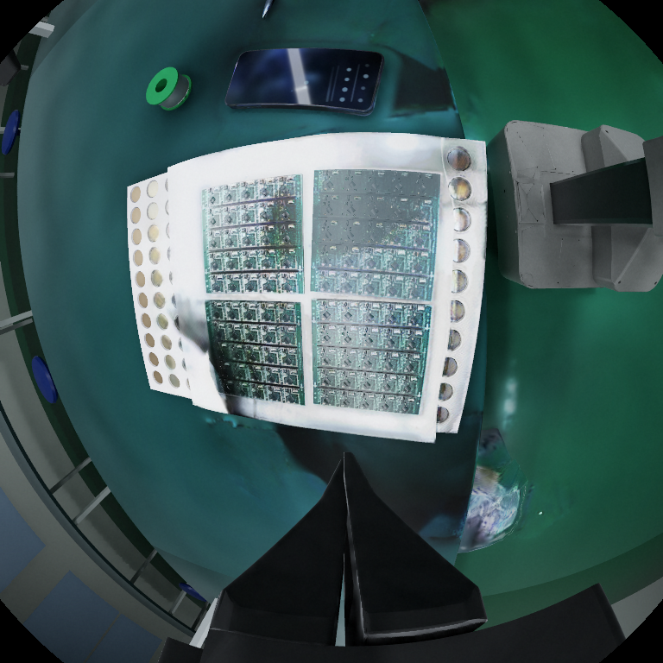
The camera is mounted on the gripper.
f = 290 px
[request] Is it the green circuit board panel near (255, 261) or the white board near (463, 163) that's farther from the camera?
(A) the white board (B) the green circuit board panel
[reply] B
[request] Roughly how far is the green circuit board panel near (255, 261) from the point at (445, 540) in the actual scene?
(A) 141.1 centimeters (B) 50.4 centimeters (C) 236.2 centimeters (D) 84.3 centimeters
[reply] B
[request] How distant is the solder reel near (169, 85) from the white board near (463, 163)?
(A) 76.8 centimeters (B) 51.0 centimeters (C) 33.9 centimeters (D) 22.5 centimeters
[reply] C
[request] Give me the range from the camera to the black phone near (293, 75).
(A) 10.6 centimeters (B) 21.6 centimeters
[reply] B
